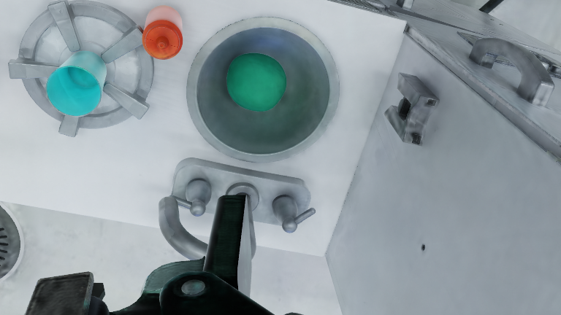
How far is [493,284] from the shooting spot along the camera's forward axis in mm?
401

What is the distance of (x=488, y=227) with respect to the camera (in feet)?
1.380

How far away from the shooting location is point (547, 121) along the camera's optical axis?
1.354 feet

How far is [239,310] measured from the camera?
0.336ft

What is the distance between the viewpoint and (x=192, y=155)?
26.81 inches

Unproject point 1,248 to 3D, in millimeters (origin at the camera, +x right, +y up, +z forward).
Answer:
(-550, -179, 1206)

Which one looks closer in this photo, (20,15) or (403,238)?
(403,238)

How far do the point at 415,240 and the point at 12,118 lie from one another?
0.427 metres

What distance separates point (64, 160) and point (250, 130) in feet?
0.685

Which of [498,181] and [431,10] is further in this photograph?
[431,10]

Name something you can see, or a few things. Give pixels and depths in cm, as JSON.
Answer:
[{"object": "faucet handle", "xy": [199, 193], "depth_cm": 65.2}, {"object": "green ball", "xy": [261, 84], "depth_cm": 65.6}, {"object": "red ketchup bottle", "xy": [160, 39], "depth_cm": 52.0}, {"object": "teal cup", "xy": [77, 95], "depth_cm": 59.8}, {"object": "faucet spout", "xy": [172, 213], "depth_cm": 57.0}]

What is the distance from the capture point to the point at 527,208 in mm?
382

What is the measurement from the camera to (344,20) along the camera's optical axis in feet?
2.080

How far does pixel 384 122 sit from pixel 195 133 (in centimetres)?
20.5

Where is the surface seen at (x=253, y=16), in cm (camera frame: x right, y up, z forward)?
(-2.8, 14.4, 62.2)

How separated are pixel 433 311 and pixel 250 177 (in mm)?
278

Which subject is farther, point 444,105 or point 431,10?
point 431,10

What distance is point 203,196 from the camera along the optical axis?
65.2 centimetres
